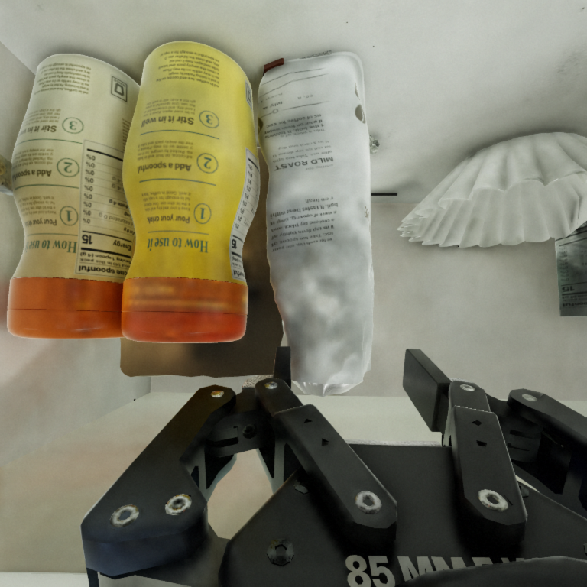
left or right to line up w/ the yellow canister at <182, 201>?
Answer: Left
left or right of the jaws: pixel <359, 167>
Answer: Right
Along the gripper's pointing direction, how far is the fingertip plane from the coffee bag at <305, 231>?
Answer: 3.9 cm
I want to know how far the white coffee filters at <508, 196> is from the camera.
Answer: 37.1 cm
How deep is the yellow canister at <182, 201> relative to the fingertips, in the gripper's pointing direction?
Answer: 2.5 cm
Nearest to the fingers out of pixel <56, 82> and pixel <465, 326>?
Answer: Pixel <56, 82>
